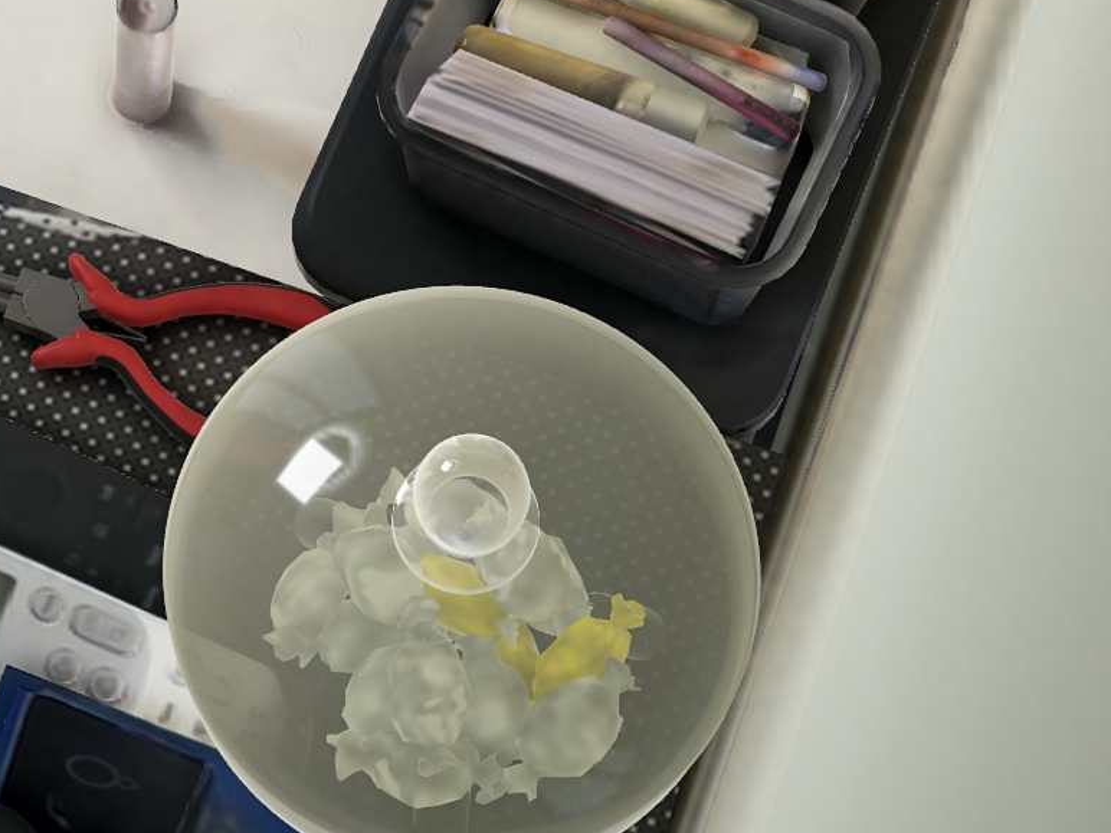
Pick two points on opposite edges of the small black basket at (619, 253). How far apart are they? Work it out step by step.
Real size ~ 12.8 cm
Edges: (411, 5), (831, 192)
Apparent size = sqrt((831 - 411)**2 + (192 - 5)**2) = 460 px
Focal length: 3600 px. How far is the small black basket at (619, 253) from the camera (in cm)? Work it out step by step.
Distance = focal length * real size / apparent size = 3600 * 12.8 / 460 = 100.2 cm
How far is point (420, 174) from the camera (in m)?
1.033
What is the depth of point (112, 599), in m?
0.990
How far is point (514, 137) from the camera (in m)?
0.987
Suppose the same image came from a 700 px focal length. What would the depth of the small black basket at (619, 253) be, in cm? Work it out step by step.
Distance = focal length * real size / apparent size = 700 * 12.8 / 460 = 19.5 cm
